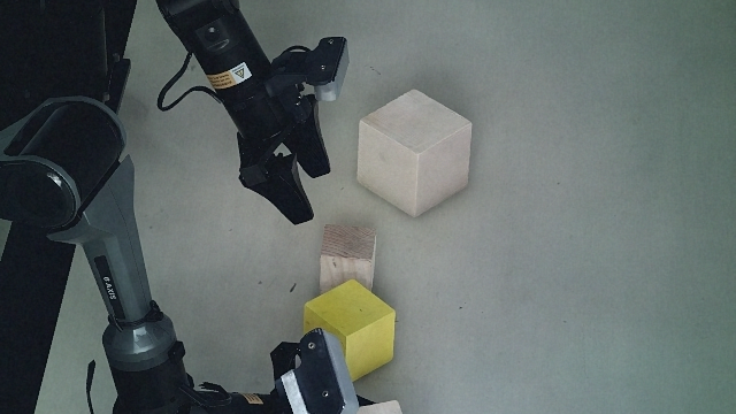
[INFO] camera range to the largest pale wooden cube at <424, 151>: 2.65 m
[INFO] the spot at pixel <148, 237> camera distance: 2.65 m
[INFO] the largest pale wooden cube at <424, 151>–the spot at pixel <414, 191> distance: 0.05 m
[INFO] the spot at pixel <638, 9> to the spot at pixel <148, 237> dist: 0.67 m
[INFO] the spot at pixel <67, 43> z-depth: 2.72 m
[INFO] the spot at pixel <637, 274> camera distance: 2.63 m
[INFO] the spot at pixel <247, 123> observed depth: 2.48 m
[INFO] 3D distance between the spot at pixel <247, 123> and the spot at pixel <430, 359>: 0.28 m
